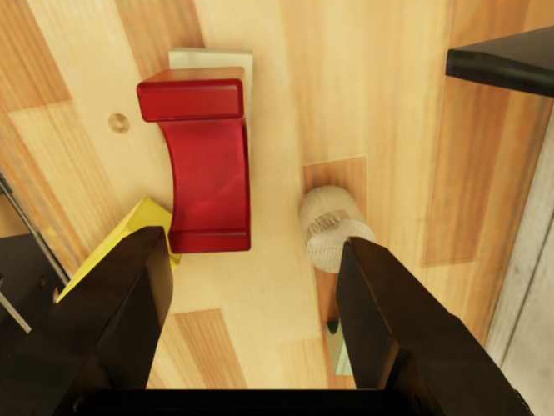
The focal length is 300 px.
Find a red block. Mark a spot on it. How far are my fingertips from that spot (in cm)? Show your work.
Where the fingertips would meet: at (253, 270), depth ≈ 9.1 cm
Red block: at (215, 122), depth ≈ 9.7 cm
Forward = object depth - fingertip depth = 9.7 - 9.1 = 0.6 cm
Right of the fingertips ≈ -1.2 cm
Down from the fingertips ≈ -4.6 cm
Straight-line distance = sqrt(forward^2 + right^2 + down^2) = sqrt(0.6^2 + (-1.2)^2 + (-4.6)^2) = 4.8 cm
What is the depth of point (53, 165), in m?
0.140
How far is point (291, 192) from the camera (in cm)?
14.7
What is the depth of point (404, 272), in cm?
7.1
